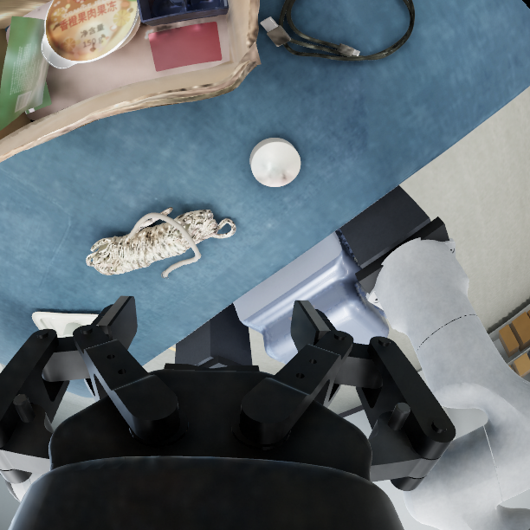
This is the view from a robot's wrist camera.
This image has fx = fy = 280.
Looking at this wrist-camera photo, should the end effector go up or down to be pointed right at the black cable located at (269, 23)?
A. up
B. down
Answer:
A
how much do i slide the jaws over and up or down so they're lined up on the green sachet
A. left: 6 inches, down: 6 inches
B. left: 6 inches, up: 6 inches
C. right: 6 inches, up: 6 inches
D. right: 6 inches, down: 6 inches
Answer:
B
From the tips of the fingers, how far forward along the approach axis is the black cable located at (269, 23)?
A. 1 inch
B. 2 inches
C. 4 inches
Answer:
C
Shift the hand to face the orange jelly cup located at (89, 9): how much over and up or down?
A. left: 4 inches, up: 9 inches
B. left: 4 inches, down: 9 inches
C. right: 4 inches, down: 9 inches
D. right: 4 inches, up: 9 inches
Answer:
A
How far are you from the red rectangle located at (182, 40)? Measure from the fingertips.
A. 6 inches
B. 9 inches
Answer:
B
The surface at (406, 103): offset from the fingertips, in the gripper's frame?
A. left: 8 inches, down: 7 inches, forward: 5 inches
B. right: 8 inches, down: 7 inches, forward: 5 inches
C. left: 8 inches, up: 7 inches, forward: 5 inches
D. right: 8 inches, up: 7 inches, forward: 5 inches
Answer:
D
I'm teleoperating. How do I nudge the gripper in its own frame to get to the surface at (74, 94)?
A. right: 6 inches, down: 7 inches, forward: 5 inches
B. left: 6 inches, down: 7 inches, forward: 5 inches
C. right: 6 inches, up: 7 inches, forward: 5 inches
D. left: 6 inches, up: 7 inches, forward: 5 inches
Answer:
D
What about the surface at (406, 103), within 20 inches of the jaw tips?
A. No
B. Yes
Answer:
B
